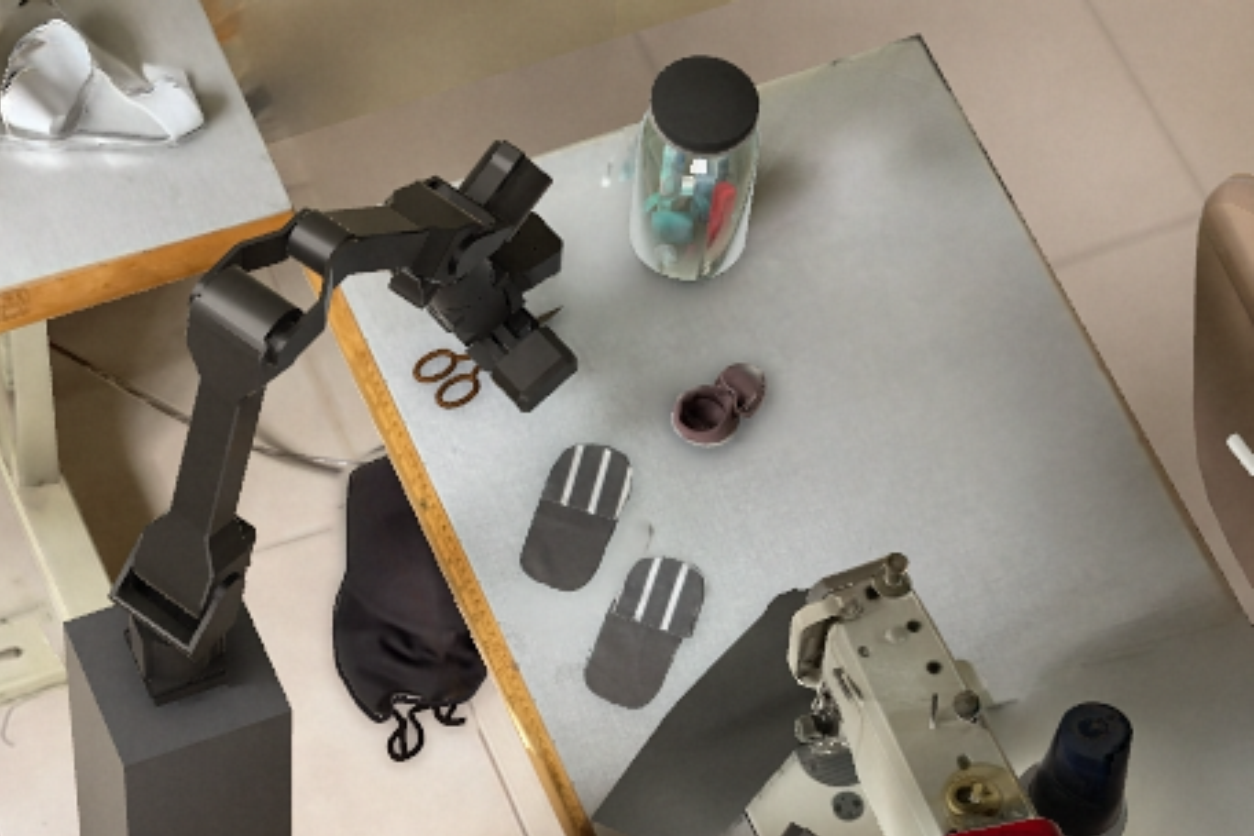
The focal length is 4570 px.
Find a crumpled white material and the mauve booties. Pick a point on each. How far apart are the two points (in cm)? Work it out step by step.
Crumpled white material: pixel (67, 78), depth ≈ 382.9 cm
Mauve booties: pixel (705, 402), depth ≈ 373.7 cm
Offset across the image ≈ 59.8 cm
Depth offset = 382.9 - 373.7 = 9.2 cm
Distance = √(offset across the image² + depth offset²) = √(59.8² + 9.2²) = 60.5 cm
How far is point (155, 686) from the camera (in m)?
3.552
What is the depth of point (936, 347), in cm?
378.4
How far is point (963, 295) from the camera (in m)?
3.813
